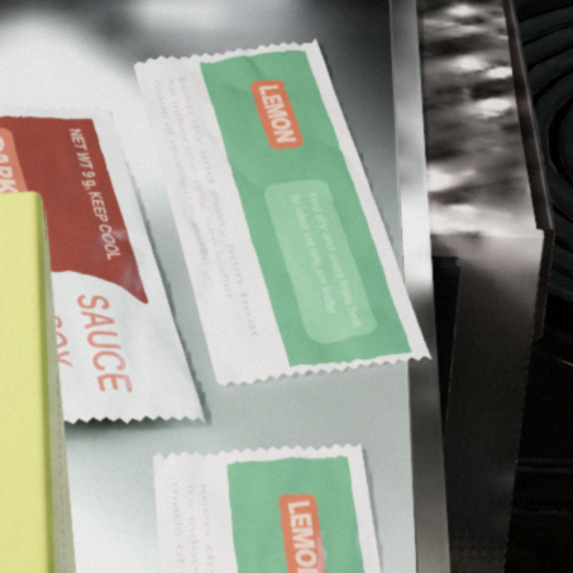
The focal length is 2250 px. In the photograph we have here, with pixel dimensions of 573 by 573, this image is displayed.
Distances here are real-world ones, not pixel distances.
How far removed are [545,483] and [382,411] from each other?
30.2 centimetres

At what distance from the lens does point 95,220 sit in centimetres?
40.8

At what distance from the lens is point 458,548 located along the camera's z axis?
47.4 cm

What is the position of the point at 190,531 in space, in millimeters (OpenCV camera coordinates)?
(-15, 39, 358)

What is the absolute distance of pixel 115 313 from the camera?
1.275ft

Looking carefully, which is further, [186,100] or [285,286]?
[186,100]

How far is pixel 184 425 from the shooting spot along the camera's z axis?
37.7cm

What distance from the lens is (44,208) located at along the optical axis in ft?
1.337

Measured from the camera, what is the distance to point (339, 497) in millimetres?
363

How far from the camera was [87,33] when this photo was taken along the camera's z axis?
458mm

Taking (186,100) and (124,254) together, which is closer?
(124,254)

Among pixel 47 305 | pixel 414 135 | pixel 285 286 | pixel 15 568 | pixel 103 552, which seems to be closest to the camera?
pixel 15 568

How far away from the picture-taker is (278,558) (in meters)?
0.352

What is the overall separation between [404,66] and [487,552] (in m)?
0.105

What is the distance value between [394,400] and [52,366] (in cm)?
21.4

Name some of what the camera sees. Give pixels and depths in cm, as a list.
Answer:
- flat packet [244, 542]: 35.6 cm
- sachet [248, 141]: 43.0 cm

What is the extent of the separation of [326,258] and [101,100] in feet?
0.211

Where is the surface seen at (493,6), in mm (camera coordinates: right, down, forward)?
(43, -58, 469)
